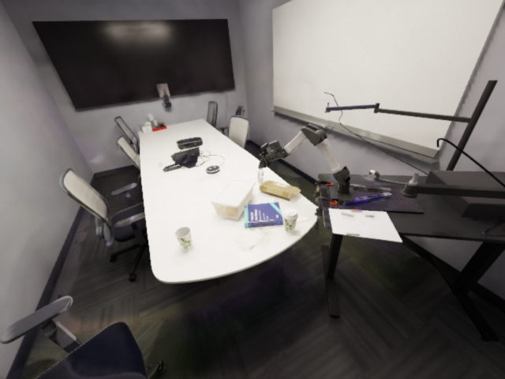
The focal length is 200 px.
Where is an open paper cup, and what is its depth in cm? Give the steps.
Location: (182, 231)
Endpoints: (182, 227), (185, 250)
Apparent span = sqrt((185 - 182)^2 + (250 - 227)^2) = 23 px
True span ≈ 12.7 cm
Depth = focal length * true span / apparent span = 200 * 12.7 / 23 = 110.4 cm
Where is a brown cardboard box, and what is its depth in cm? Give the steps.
Location: (274, 189)
Endpoints: (259, 185), (295, 194)
Apparent span = sqrt((295 - 259)^2 + (194 - 185)^2) = 37 px
True span ≈ 29.2 cm
Depth = focal length * true span / apparent span = 200 * 29.2 / 37 = 157.8 cm
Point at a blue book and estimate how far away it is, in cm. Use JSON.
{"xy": [261, 216], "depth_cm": 129.4}
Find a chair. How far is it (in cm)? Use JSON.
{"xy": [132, 218], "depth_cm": 162.0}
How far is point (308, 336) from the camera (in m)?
1.380
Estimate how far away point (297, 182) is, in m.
3.086
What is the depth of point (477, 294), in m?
1.525
